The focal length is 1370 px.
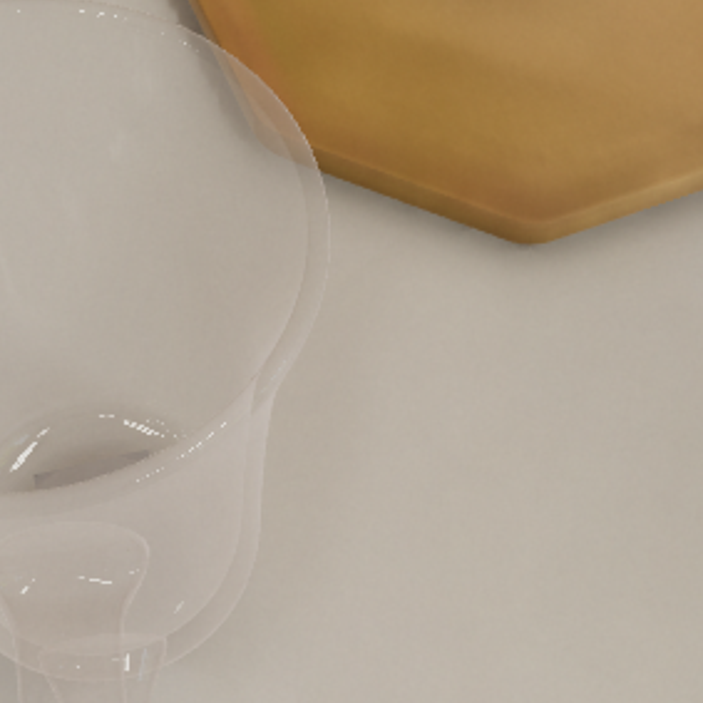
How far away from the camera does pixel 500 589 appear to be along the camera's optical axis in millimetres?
266

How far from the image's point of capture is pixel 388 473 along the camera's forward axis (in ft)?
0.911

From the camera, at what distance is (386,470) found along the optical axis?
278 mm

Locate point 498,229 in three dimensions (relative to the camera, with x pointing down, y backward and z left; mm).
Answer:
(-26, -305, -32)

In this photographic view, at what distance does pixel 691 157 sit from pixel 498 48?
0.051 meters

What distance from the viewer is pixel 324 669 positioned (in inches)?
10.06

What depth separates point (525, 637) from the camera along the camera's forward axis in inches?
10.27

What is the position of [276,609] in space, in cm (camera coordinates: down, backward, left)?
(5.0, -26.1, 1.4)

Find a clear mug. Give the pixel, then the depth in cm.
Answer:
[90, 329], 25.0 cm

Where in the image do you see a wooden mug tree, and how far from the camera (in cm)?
(547, 18), 33.1 cm

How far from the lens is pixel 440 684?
255mm

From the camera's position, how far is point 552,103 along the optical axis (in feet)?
1.042

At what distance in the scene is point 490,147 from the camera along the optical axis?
31.0 cm
